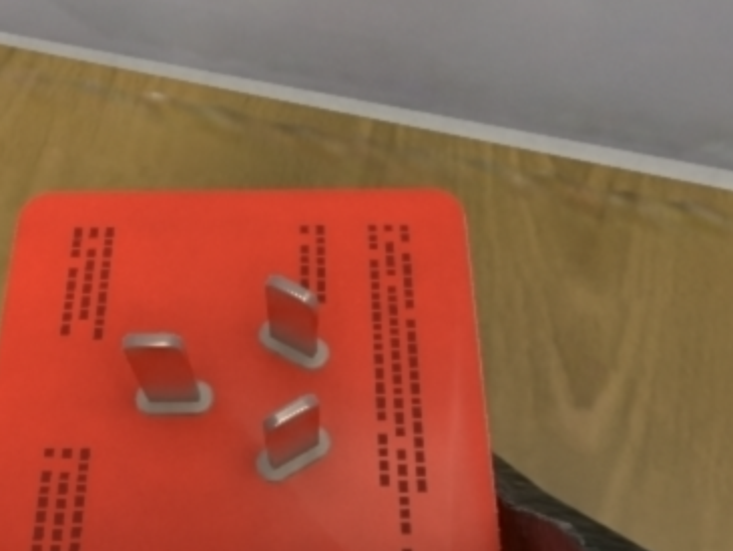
Query: The red cube socket located at (197, 501) — depth? Reply in plain English.
Result: About 95 mm.
Query: Pick the farther one: point (250, 356) or point (31, 91). Reply in plain English.
Result: Looks like point (31, 91).
Query: Which is further into the scene, point (505, 487) or point (145, 81)? Reply in plain English.
Result: Point (145, 81), it's more distant.
Query: I want to know how far point (368, 196) is from the camera. Reply in plain English.
Result: The depth is 116 mm.
Query: The red cube socket located at (197, 501) from point (145, 81), distance? Reply in plain English.
Result: roughly 133 mm
Query: From the camera, how far is point (229, 336)? Reply in plain English.
Result: 105 mm.
Query: Tell me how far into the scene point (85, 495) sits, measured from the camera. Reply in plain English.
Result: It's about 95 mm away.
